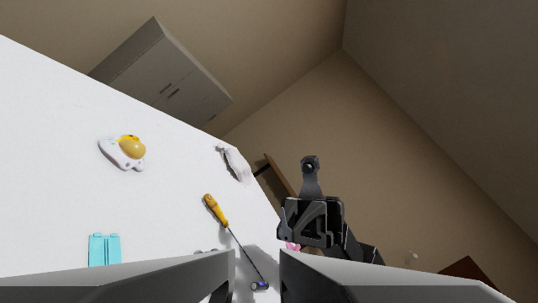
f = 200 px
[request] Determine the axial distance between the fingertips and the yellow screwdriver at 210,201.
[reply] 12.7 inches
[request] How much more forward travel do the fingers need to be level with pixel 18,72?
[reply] 5.9 inches
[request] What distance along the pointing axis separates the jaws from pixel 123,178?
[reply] 7.5 inches
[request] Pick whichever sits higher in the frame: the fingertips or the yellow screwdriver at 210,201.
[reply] The yellow screwdriver at 210,201
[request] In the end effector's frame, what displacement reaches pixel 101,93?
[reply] Left 11.4 inches, then up 6.3 inches, then forward 10.2 inches
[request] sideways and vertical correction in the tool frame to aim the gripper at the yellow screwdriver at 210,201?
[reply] Left 4.5 inches, then down 1.7 inches
